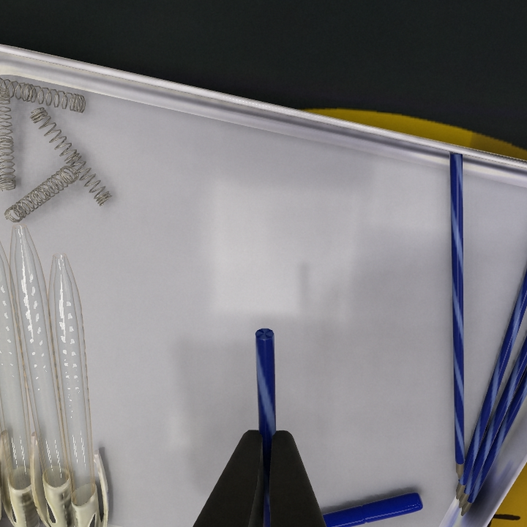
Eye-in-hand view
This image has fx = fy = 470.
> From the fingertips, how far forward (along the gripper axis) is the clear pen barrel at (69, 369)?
Still 5.1 cm.
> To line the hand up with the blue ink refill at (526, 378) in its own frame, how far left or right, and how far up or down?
To center the blue ink refill at (526, 378) on the tool axis, the gripper moves 7.6 cm to the right and 2.4 cm down.
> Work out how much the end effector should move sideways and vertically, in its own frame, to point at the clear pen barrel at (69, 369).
The alignment correction needed for the clear pen barrel at (69, 369) in the tool frame is 6.3 cm to the left and 2.3 cm down.
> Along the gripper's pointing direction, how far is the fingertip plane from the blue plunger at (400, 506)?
About 4.6 cm, forward only.
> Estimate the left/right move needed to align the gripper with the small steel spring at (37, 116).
Roughly 5.8 cm to the left for the small steel spring at (37, 116).
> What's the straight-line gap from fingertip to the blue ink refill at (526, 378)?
Something like 9.4 cm.
